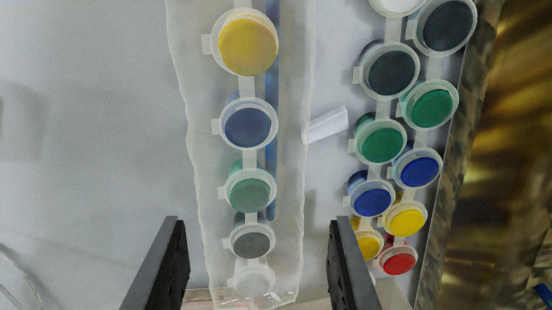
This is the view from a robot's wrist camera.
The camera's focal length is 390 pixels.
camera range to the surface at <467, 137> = 0.145 meters
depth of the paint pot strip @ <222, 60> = 0.110 meters
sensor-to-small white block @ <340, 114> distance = 0.145 meters
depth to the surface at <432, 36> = 0.121 meters
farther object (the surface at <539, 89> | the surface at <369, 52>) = the surface at <369, 52>
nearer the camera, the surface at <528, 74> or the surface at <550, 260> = the surface at <528, 74>
